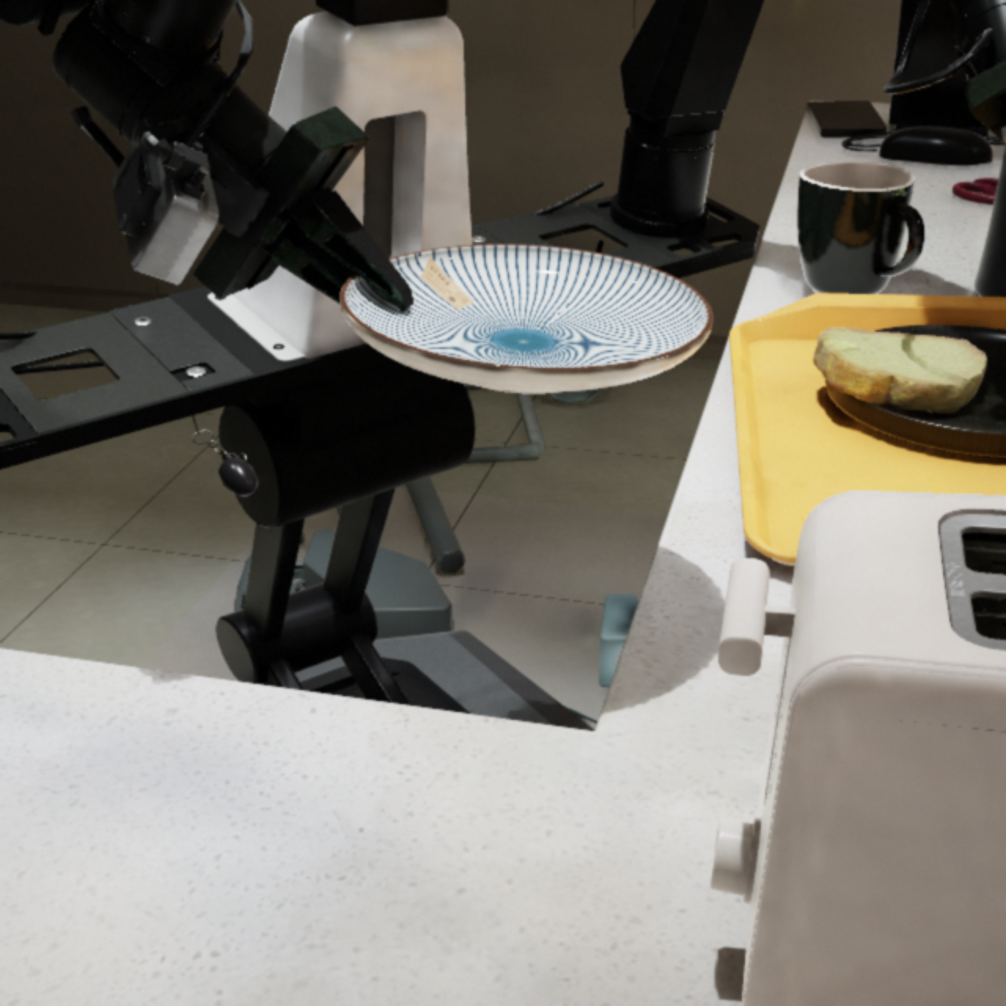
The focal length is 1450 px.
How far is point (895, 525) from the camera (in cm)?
48.9
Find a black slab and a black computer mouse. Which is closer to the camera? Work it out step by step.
Black slab: pixel (862, 120), depth ≈ 176.6 cm
Black computer mouse: pixel (909, 139), depth ≈ 160.5 cm
Comparison: 160.5 < 176.6
Answer: black computer mouse
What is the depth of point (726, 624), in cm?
46.2
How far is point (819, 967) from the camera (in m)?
0.46
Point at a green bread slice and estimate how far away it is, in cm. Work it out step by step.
Pixel: (947, 378)
Edge pixels: (812, 362), (982, 379)
Size in pixels = sqrt((982 - 812)^2 + (379 - 362)^2) = 171 px
Real size ≈ 11.1 cm
Distance = focal length * real size / size in pixels = 1450 * 11.1 / 171 = 94.1 cm
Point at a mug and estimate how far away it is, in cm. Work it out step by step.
Pixel: (837, 201)
Edge pixels: (797, 227), (923, 227)
Size in pixels = 923 - 797 = 126 px
Real size ≈ 10.4 cm
Distance = focal length * real size / size in pixels = 1450 * 10.4 / 126 = 119.7 cm
